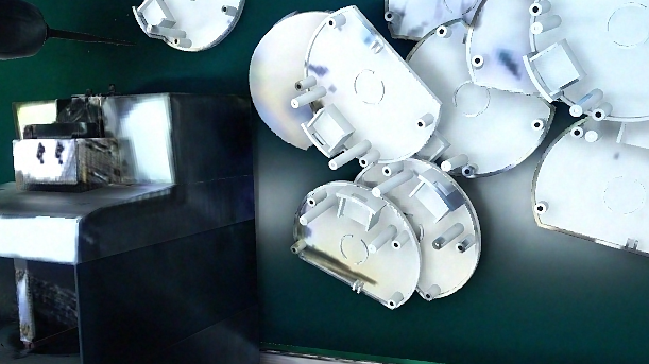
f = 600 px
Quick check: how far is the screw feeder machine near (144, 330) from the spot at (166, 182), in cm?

Around 7.9 cm.

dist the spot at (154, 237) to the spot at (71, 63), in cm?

Around 22.1 cm.

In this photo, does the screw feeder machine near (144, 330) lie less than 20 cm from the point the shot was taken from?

No.

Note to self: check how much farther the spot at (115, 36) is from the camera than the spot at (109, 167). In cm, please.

Around 10.5 cm.

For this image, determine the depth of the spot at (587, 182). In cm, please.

Around 30.1 cm.

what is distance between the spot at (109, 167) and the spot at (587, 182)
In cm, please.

Around 25.1 cm.

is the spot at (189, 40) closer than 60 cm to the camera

Yes.

